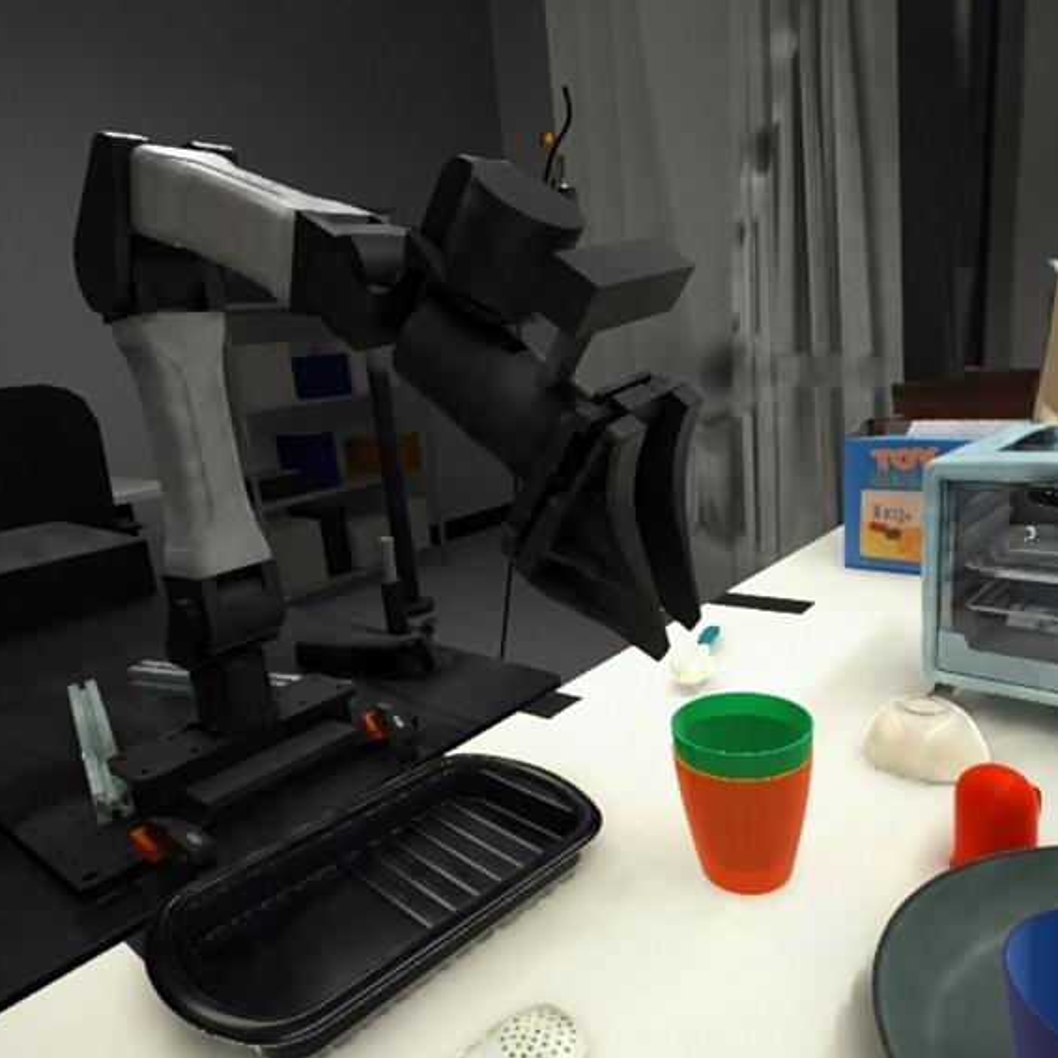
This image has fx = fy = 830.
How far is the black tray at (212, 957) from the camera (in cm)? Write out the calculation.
True size ≈ 25.2 cm
Opposite edges: (183, 1019), (533, 764)
Size in the image = √((533 − 183)² + (1019 − 764)²) = 433 px
Distance from the camera = focal length × true size / size in the image = 830 × 25.2 / 433 = 48.3 cm
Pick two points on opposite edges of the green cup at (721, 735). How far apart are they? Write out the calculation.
True size ≈ 7.4 cm
Opposite edges: (671, 735), (813, 735)
Size in the image = 813 − 671 = 142 px
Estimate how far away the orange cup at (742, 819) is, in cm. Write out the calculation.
True size ≈ 6.2 cm
Opposite edges: (686, 817), (803, 823)
Size in the image = √((803 − 686)² + (823 − 817)²) = 117 px
Distance from the camera = focal length × true size / size in the image = 830 × 6.2 / 117 = 44.0 cm
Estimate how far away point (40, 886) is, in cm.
58.0
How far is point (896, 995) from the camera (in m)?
0.357
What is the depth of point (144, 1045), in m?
0.396
